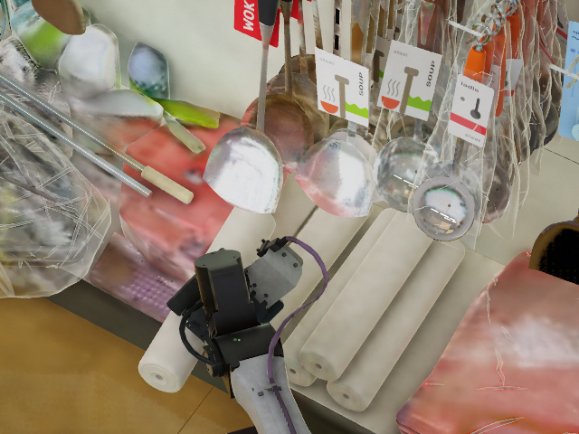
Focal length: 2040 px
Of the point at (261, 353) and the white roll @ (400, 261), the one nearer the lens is the point at (261, 353).
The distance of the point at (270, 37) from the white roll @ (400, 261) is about 0.55 m.
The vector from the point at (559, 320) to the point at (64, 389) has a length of 0.69 m.
